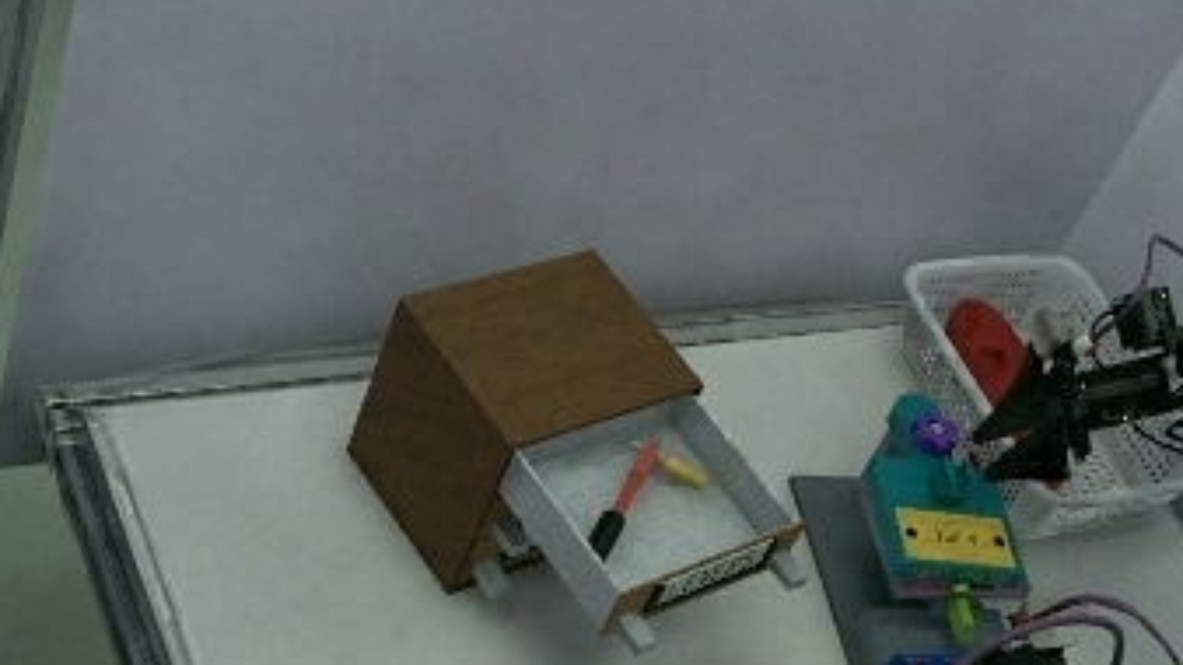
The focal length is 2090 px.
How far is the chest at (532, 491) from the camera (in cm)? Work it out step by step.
Physical size ≈ 29.5 cm
Edges: (427, 568), (694, 374)
Size in pixels = √((694 - 427)² + (568 - 374)²) = 330 px
Depth = focal length · physical size / size in pixels = 2090 · 29.5 / 330 = 186.8 cm
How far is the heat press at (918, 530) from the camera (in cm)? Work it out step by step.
Physical size ≈ 19.9 cm
Edges: (815, 565), (1004, 502)
Size in pixels = √((1004 - 815)² + (565 - 502)²) = 199 px
Depth = focal length · physical size / size in pixels = 2090 · 19.9 / 199 = 209.0 cm
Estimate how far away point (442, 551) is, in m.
1.86
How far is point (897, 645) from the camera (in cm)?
197.7
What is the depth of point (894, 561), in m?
1.94
